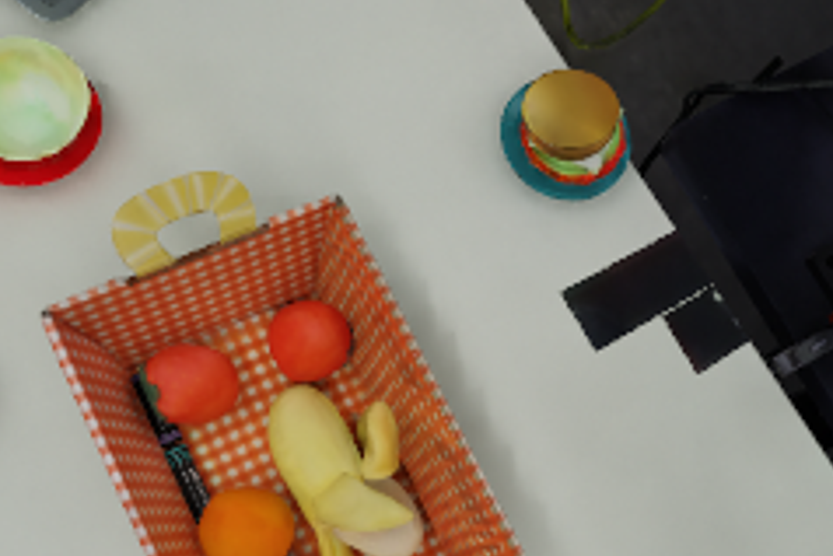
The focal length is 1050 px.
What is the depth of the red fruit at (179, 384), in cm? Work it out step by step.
Actual size ≈ 5.5 cm
Edges: (140, 384), (237, 384)
Size in pixels = 237 − 140 = 97 px
Distance = focal length × actual size / size in pixels = 1050 × 5.5 / 97 = 59.5 cm
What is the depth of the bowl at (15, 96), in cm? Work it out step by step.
Actual size ≈ 7.6 cm
Edges: (17, 38), (17, 160)
Size in pixels = 160 − 38 = 122 px
Distance = focal length × actual size / size in pixels = 1050 × 7.6 / 122 = 65.4 cm
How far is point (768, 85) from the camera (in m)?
0.809
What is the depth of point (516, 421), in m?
0.717
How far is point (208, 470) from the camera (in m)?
0.654
